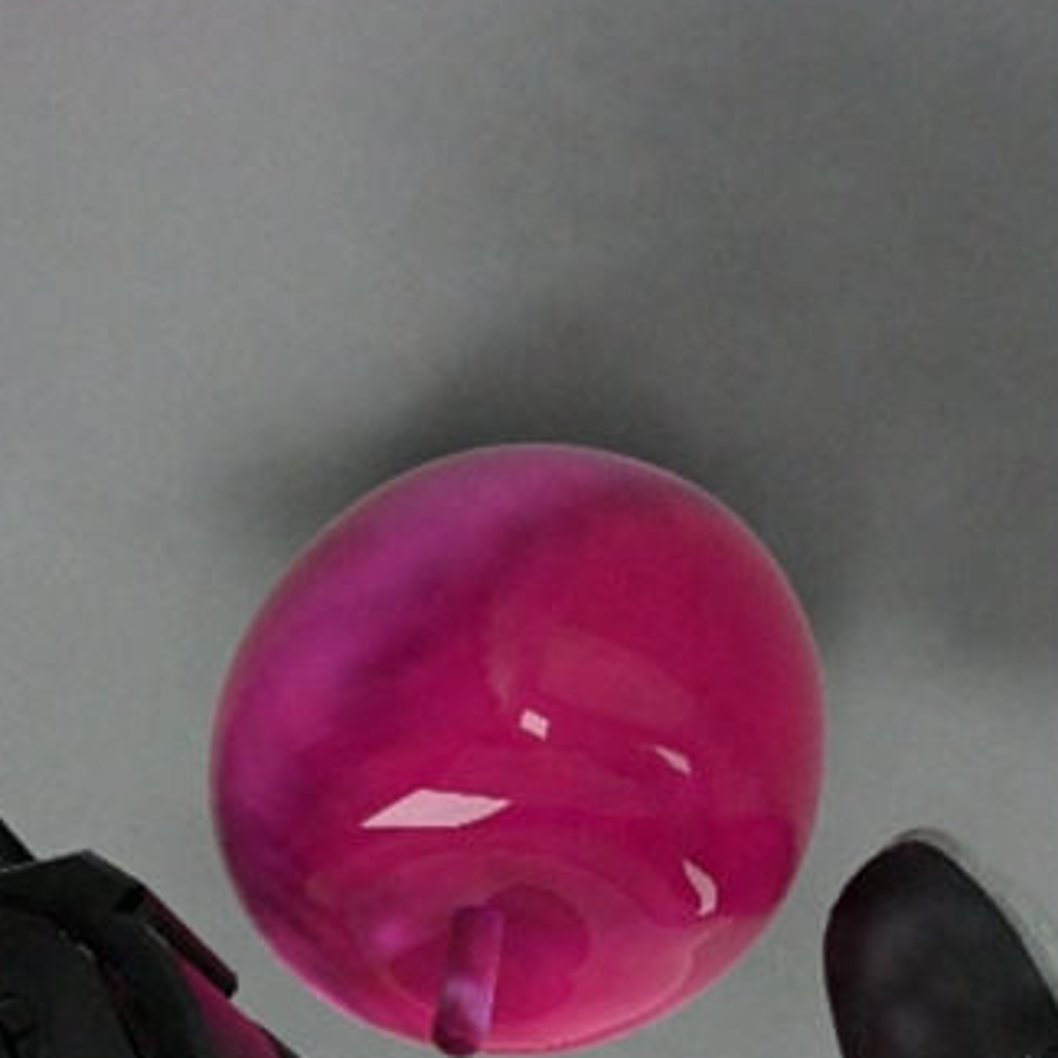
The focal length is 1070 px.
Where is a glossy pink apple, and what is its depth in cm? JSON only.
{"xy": [422, 801], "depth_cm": 10.7}
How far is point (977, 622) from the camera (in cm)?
15.6
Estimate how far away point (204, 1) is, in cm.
11.6
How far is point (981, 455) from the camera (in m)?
0.14
